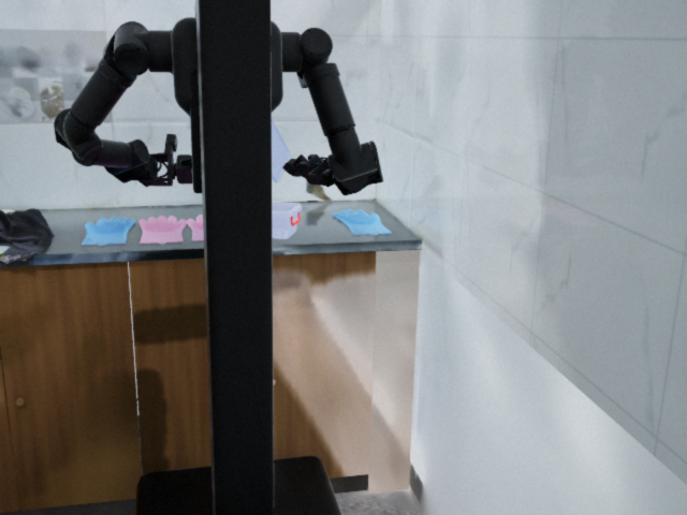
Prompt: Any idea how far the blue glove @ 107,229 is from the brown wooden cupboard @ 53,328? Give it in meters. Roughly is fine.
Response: 0.4

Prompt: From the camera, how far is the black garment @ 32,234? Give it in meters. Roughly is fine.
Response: 2.2

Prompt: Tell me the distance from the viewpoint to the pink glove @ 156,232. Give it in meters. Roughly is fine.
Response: 2.4

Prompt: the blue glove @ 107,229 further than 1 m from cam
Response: yes

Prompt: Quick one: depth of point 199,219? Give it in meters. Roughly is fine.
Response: 2.5

